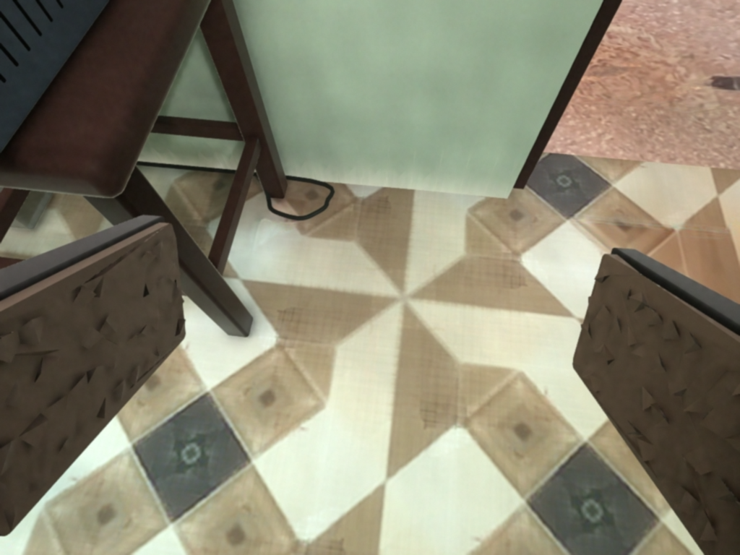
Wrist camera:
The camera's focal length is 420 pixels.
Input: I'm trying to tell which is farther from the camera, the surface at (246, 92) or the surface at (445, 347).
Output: The surface at (445, 347).
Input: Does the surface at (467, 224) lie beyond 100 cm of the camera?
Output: No.
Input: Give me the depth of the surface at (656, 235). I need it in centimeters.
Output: 80.3 cm.
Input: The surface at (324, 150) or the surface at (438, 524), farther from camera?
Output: The surface at (324, 150).
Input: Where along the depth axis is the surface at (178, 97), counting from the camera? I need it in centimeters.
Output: 70.8 cm.
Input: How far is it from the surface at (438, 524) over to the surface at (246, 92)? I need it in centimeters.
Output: 67.9 cm.
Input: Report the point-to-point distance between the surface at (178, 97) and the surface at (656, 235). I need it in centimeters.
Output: 90.2 cm.
